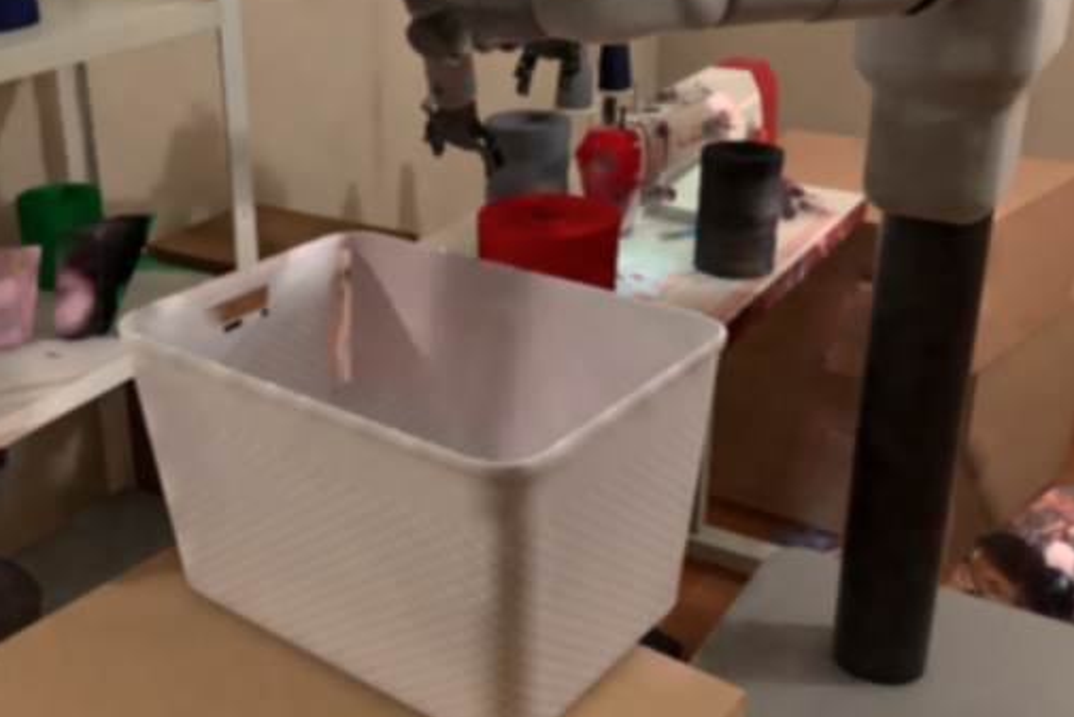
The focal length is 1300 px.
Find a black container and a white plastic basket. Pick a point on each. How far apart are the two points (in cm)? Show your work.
Black container: pixel (107, 271), depth ≈ 165.8 cm
White plastic basket: pixel (375, 522), depth ≈ 107.1 cm
Difference in the image plane ≈ 41.5 cm
Depth difference = 165.8 - 107.1 = 58.7 cm
Distance = √(difference in the image plane² + depth difference²) = √(41.5² + 58.7²) = 71.9 cm
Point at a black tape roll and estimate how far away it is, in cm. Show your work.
Pixel: (747, 192)
Opposite edges: (733, 280), (743, 140)
Span in the image = √((743 - 733)² + (280 - 140)²) = 140 px
Real span ≈ 20.0 cm
Distance = focal length · real span / span in the image = 1300 · 20.0 / 140 = 185.7 cm
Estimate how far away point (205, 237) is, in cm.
210.1
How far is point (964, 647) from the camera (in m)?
1.884
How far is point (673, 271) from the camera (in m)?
1.885
